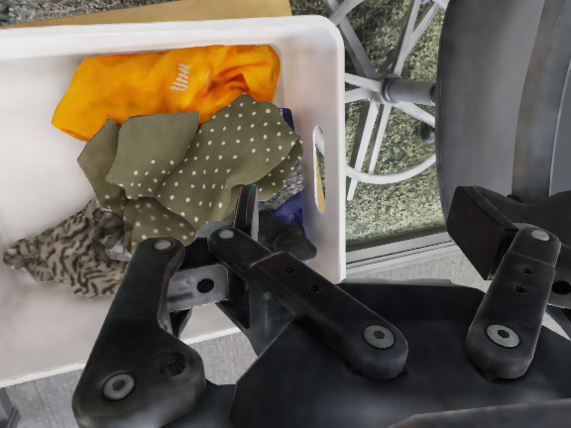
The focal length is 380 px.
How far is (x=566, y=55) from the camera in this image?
13.18 inches

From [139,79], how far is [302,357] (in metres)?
0.366

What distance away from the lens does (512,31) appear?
1.589ft

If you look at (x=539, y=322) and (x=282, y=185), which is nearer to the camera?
(x=539, y=322)

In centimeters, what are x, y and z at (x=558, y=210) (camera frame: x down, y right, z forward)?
(-0.3, 21.5, 30.3)

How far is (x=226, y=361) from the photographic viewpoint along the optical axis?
1446 mm

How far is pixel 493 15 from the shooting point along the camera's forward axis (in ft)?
1.547

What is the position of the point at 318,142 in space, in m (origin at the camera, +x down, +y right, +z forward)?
(-0.185, 0.085, 0.975)

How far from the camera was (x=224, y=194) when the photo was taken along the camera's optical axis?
14.70 inches

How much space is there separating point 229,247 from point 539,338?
0.261 feet

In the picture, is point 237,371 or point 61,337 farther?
point 237,371

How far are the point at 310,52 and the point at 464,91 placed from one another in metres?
0.242

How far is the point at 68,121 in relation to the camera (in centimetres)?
38.6

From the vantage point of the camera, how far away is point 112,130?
37.9 centimetres

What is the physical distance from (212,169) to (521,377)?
1.105 feet

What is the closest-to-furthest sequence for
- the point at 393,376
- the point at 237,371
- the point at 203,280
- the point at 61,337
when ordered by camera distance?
the point at 393,376, the point at 203,280, the point at 61,337, the point at 237,371

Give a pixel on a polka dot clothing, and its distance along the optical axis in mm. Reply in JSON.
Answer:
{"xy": [154, 165], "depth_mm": 386}

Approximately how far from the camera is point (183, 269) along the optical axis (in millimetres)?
111
